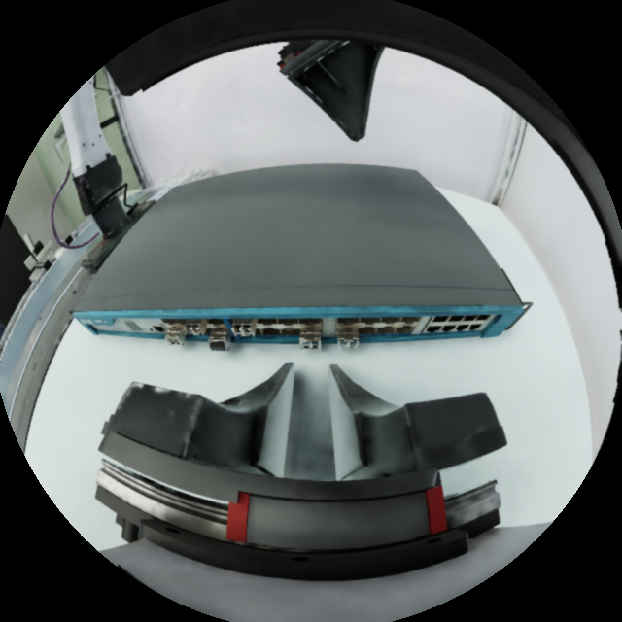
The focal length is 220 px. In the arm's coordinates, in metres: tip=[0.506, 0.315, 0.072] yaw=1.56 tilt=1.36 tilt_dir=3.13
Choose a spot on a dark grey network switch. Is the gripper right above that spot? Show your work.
Dark grey network switch: pixel (326, 225)
Spot straight below the gripper: (312, 370)
Offset right in the picture ≈ 0.013 m
Offset up in the picture ≈ 0.112 m
Picture right, in the arm's axes = (cos(yaw), sin(yaw)) = (cos(1.56), sin(1.56)) = (0.011, 1.000)
Picture up, in the arm's axes = (-sin(yaw), cos(yaw)) = (-1.000, 0.011)
Move = offset right × picture right + offset up × picture up = 0.013 × (0.011, 1.000) + 0.112 × (-1.000, 0.011) = (-0.112, 0.014) m
Goal = tip + move = (0.506, 0.315) + (-0.112, 0.014) = (0.394, 0.329) m
Distance to move = √((-0.112)² + 0.014²) = 0.113 m
Lined up (within 0.02 m)? 0.113 ≥ 0.02, so no
